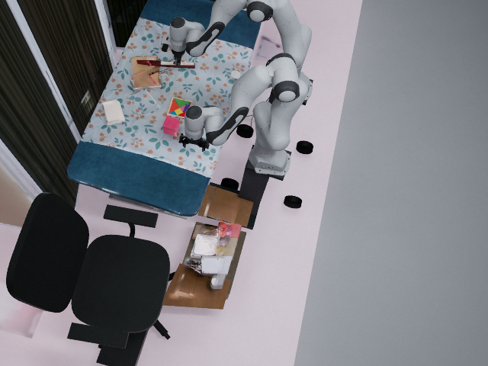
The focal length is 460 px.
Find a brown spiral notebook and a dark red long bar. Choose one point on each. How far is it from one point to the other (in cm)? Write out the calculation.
Brown spiral notebook: at (152, 77), depth ≈ 261.7 cm
Dark red long bar: at (149, 63), depth ≈ 263.2 cm
Difference in the image plane ≈ 8.4 cm
Depth difference = 263.2 − 261.7 = 1.5 cm
Straight-line distance = √(difference in the image plane² + depth difference²) = √(8.4² + 1.5²) = 8.5 cm
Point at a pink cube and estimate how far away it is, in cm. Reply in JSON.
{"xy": [168, 125], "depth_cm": 243.6}
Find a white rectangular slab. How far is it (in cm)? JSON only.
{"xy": [113, 108], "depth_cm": 250.7}
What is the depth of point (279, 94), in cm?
183.2
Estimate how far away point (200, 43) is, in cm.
228.9
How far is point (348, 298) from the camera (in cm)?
296.9
